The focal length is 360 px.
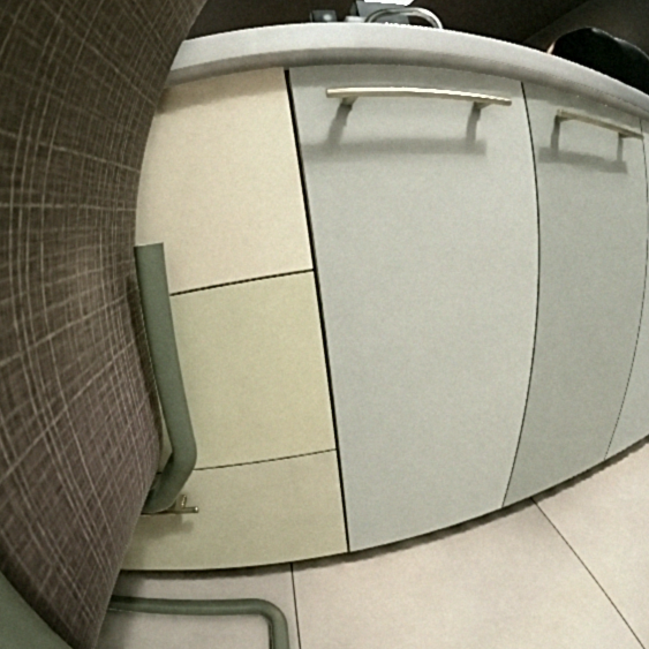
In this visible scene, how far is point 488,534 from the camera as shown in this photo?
1.923 ft

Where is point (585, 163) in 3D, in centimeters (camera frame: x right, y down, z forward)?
(37.9, -23.7, 38.2)

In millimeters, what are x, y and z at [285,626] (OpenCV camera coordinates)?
(-57, 495, 431)

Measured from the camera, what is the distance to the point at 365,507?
488 millimetres

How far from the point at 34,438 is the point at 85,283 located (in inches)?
4.74

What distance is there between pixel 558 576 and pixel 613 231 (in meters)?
0.61

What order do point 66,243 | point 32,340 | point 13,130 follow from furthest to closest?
point 66,243, point 32,340, point 13,130

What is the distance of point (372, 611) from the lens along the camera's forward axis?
468 mm

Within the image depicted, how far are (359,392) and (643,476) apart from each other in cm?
84.2

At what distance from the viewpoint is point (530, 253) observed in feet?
1.34

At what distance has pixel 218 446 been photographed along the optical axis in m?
0.42

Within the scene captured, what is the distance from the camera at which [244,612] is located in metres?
0.47

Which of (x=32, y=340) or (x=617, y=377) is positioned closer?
(x=32, y=340)

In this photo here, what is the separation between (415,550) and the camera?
58.7 cm

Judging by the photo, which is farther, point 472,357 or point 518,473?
point 518,473

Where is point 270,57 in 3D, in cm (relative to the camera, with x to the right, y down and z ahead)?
(-5.0, -27.4, 28.8)

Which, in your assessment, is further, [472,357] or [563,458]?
[563,458]

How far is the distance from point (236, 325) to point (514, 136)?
16.22 inches

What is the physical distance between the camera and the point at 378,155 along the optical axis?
348 mm

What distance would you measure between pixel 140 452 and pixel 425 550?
58.0 cm

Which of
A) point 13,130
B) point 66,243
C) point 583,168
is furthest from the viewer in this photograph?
point 583,168

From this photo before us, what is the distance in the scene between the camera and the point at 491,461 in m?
0.50

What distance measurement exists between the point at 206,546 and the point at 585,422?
70.8cm
